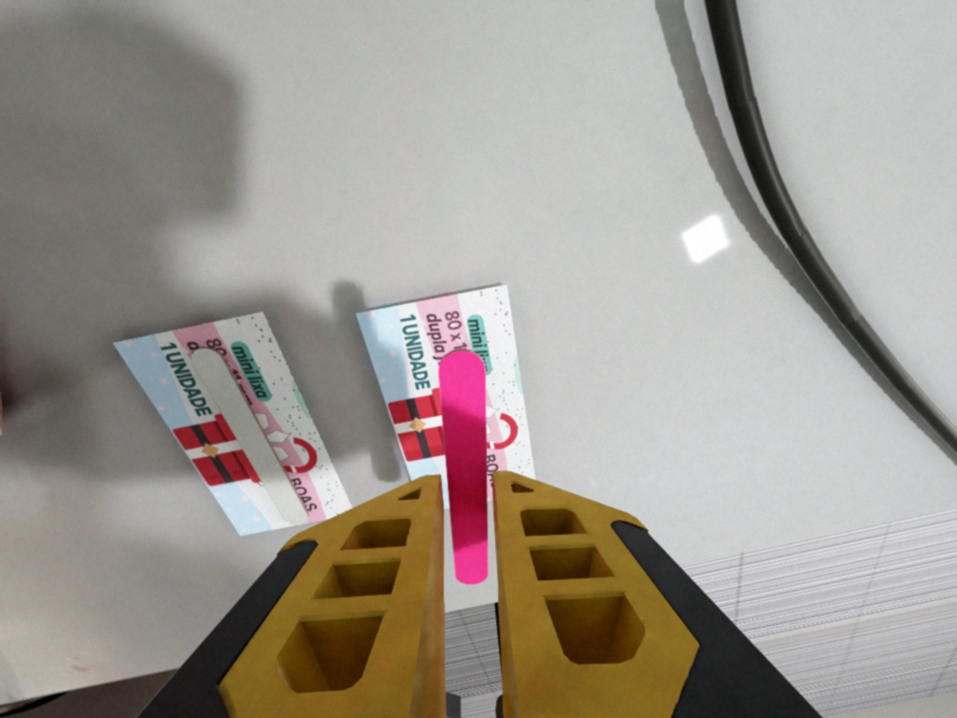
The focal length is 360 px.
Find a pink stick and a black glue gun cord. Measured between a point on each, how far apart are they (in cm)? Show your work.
Pink stick: pixel (455, 388), depth ≈ 7.8 cm
Black glue gun cord: pixel (760, 161), depth ≈ 9.8 cm
Offset across the image ≈ 10.1 cm
Depth offset = 9.8 − 7.8 = 2.0 cm
Straight-line distance = √(offset across the image² + depth offset²) = √(10.1² + 2.0²) = 10.3 cm
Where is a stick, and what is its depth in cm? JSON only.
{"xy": [230, 389], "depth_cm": 12.3}
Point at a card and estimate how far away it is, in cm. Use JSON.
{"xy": [308, 454], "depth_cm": 13.8}
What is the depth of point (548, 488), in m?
0.08
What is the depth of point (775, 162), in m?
0.10
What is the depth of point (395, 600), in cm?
4.8
